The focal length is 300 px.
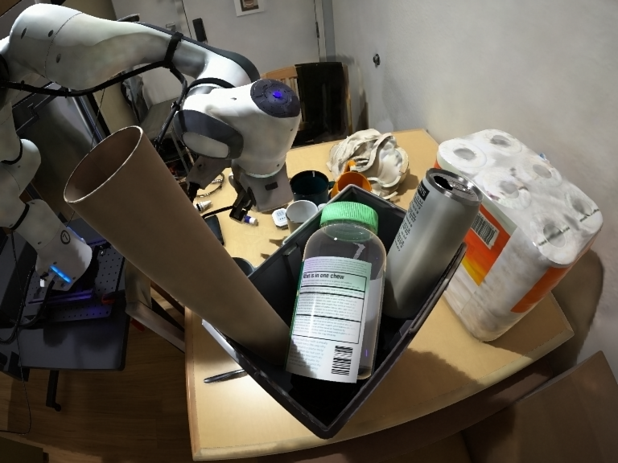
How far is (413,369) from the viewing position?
20.21 inches

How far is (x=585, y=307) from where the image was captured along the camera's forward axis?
464 millimetres

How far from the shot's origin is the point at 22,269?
697 millimetres

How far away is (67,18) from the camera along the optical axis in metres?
0.227

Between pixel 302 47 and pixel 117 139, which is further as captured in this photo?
pixel 302 47

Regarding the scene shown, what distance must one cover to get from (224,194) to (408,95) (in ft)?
2.878

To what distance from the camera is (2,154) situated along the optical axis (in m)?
0.359

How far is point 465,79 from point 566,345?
0.815m

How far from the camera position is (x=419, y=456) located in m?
0.612

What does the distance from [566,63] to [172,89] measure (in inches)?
91.76

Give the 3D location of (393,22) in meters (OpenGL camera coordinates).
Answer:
(0.366, 0.914, -1.042)

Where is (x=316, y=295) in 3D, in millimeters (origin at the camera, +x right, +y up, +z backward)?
(6, -52, -239)

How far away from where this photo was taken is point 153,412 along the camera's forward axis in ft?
3.697

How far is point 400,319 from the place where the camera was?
43.5cm

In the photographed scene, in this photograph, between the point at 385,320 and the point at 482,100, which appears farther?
the point at 482,100

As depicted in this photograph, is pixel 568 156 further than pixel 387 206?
Yes

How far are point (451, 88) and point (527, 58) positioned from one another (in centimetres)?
36.5
